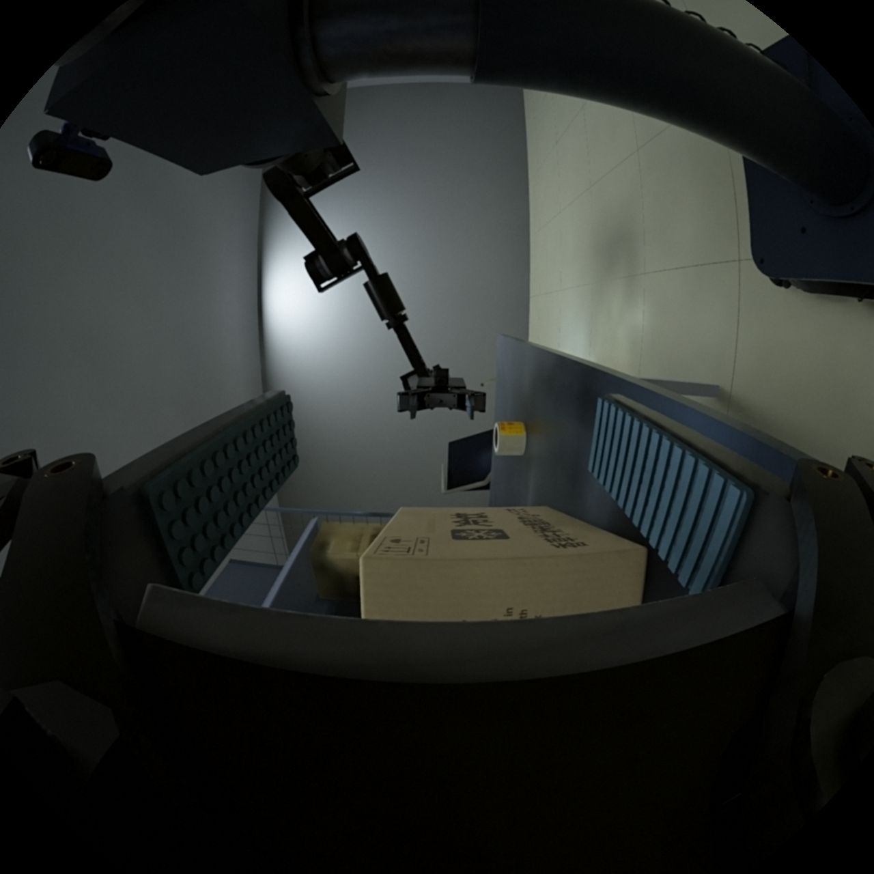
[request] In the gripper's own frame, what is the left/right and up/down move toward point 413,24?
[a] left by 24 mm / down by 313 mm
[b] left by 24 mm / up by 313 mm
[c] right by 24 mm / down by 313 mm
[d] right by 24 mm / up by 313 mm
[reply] b
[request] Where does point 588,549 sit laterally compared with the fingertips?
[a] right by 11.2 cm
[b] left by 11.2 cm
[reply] a
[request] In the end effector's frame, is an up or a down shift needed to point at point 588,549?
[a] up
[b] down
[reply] b
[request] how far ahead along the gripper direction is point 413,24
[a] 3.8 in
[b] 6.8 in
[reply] b
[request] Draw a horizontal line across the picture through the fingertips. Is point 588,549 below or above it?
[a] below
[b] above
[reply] a
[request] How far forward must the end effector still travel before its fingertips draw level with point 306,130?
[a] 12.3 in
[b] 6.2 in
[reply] a
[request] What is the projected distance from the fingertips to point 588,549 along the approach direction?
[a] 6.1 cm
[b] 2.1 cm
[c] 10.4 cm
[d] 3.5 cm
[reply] c
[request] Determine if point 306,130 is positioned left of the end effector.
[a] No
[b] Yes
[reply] b
